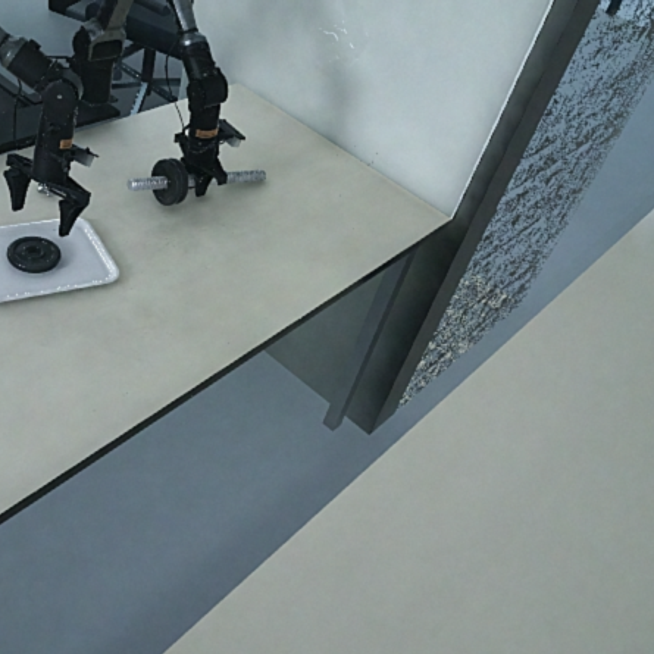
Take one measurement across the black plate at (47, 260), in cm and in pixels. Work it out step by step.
True span ≈ 9.4 cm
Edge pixels: (5, 254), (61, 254)
Span in pixels = 61 − 5 = 56 px
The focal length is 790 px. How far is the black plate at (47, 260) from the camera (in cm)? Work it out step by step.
Depth = focal length × true span / span in pixels = 790 × 9.4 / 56 = 132.6 cm
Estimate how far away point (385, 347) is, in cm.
215.4
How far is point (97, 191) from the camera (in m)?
1.616
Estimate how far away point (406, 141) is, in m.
1.847
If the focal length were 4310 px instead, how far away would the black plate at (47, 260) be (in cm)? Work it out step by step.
Depth = focal length × true span / span in pixels = 4310 × 9.4 / 56 = 723.5 cm
